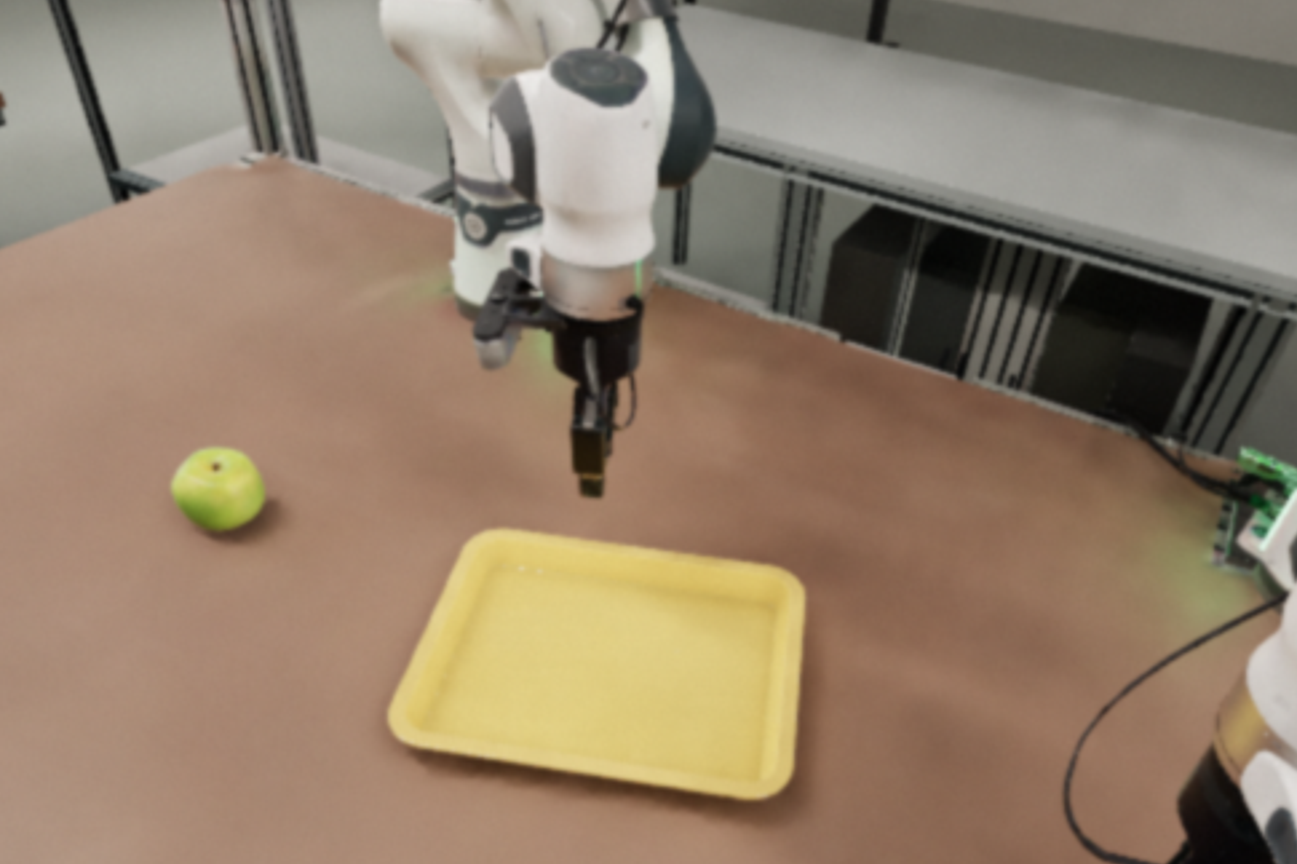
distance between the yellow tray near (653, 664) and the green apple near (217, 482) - 46.7cm.
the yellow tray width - 33.5cm.
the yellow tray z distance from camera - 90.5cm.
